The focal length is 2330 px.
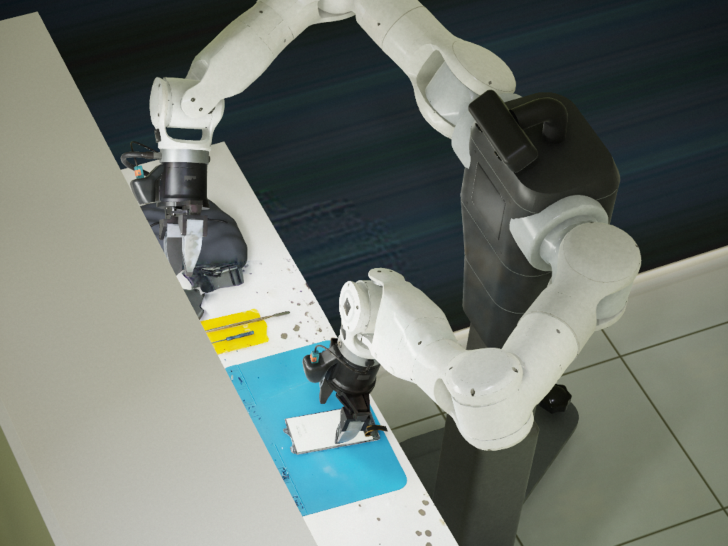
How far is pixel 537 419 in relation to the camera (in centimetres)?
458.4

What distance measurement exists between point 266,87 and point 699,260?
1040 mm

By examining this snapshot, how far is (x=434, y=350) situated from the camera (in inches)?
125.49

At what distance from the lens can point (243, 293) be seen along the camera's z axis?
12.268 feet

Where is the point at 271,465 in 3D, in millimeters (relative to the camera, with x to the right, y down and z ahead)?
(-119, 249, 3022)

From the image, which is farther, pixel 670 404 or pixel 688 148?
pixel 688 148

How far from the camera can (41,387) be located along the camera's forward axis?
307.4 cm

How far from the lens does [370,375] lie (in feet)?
11.282

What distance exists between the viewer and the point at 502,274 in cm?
344.7

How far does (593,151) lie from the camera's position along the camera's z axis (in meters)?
3.354

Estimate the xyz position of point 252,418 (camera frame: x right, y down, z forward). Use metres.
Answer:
(-0.171, 0.223, 3.572)

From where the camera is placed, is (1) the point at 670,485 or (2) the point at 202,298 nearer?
(2) the point at 202,298

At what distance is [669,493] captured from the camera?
4.567 meters

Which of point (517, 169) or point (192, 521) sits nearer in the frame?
point (192, 521)

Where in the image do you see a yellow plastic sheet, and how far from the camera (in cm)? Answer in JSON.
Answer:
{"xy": [259, 335], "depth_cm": 368.1}

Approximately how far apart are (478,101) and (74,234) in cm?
60.2

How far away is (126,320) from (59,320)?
0.091 metres

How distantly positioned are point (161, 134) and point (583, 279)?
0.717m
